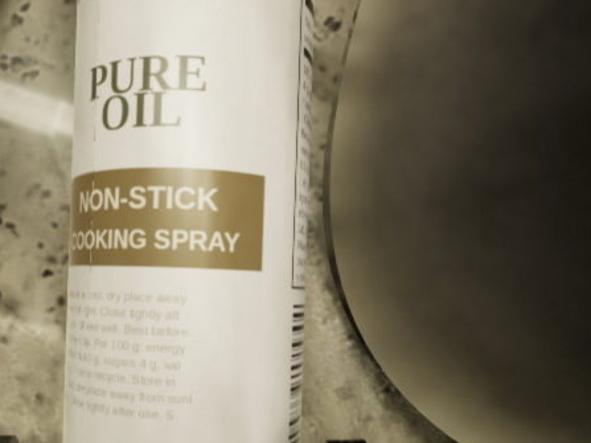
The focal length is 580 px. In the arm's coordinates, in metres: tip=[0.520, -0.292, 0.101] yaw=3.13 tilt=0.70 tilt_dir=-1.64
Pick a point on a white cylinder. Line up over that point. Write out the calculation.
White cylinder: pixel (154, 7)
Where the gripper would land: (181, 407)
Error right in the picture ≈ -0.004 m
Error up in the picture ≈ 0.083 m
Picture right, in the arm's axes = (cos(yaw), sin(yaw)) = (cos(3.13), sin(3.13)) = (-1.000, 0.012)
Picture up, in the arm's axes = (-sin(yaw), cos(yaw)) = (-0.012, -1.000)
Move = error right × picture right + error up × picture up = -0.004 × (-1.000, 0.012) + 0.083 × (-0.012, -1.000) = (0.003, -0.083) m
Target = tip + move = (0.520, -0.292) + (0.003, -0.083) = (0.523, -0.375) m
Length of the move = √(0.003² + (-0.083)²) = 0.083 m
Lined up before moving (within 0.02 m)? 0.083 ≥ 0.02, so no
